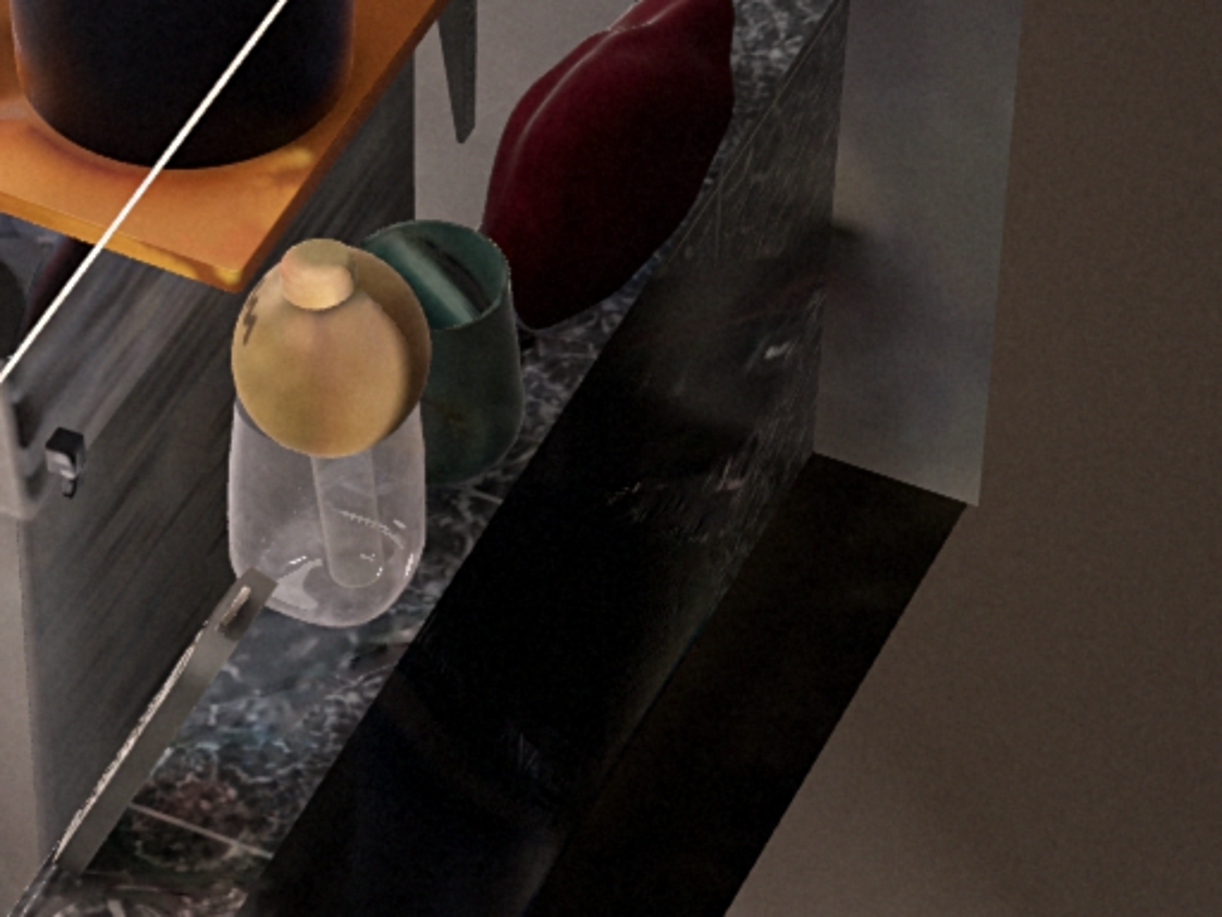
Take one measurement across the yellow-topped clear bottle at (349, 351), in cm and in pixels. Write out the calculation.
True span ≈ 12.6 cm
Opposite edges: (234, 381), (429, 331)
Apparent span = √((429 − 234)² + (381 − 331)²) = 201 px
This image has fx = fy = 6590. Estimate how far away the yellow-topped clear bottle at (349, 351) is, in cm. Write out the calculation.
Distance from the camera = focal length × true span / apparent span = 6590 × 12.6 / 201 = 413.1 cm
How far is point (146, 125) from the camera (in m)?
3.785
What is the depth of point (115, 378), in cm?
443.1
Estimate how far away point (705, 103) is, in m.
4.506
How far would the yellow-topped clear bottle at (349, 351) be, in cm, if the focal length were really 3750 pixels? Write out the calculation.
Distance from the camera = focal length × true span / apparent span = 3750 × 12.6 / 201 = 235.1 cm
